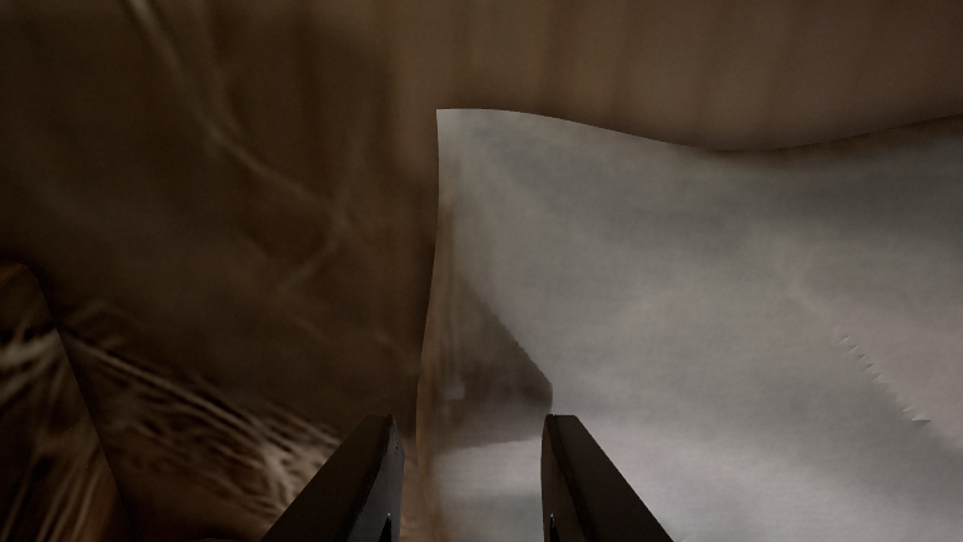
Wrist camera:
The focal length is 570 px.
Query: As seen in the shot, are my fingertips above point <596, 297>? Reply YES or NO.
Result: NO
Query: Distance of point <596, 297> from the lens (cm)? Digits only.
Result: 8.5
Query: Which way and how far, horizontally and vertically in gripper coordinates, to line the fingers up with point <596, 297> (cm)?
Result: right: 1.9 / up: 2.4
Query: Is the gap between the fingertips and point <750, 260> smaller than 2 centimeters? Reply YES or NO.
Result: NO
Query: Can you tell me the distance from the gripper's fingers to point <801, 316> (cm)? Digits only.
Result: 5.6
